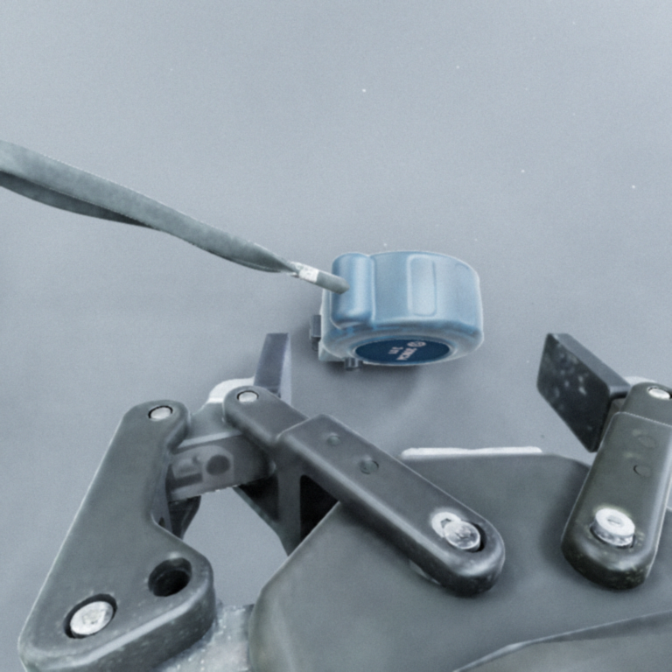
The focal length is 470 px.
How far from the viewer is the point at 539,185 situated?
9.49 inches

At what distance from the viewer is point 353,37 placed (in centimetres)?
26.1

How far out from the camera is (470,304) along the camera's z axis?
15.9cm

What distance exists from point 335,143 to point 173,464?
0.189 m

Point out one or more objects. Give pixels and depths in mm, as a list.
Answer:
- blue measuring tape [387,301]: 151 mm

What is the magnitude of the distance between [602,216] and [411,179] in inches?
3.90

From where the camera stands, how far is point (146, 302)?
209 mm

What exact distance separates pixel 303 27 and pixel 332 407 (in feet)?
0.694

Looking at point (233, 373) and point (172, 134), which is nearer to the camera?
point (233, 373)

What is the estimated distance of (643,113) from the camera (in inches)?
10.21

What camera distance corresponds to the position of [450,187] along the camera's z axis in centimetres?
23.7

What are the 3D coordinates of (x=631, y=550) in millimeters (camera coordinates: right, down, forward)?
(42, 31, 67)

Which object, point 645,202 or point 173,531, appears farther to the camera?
point 645,202

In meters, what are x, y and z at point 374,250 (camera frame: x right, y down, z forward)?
(0.018, -0.041, 0.224)

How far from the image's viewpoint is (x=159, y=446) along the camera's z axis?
0.093 metres

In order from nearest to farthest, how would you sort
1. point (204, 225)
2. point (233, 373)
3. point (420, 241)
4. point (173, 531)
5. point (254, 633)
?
point (254, 633)
point (173, 531)
point (204, 225)
point (233, 373)
point (420, 241)

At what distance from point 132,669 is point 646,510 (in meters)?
0.078

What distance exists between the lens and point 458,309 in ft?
0.505
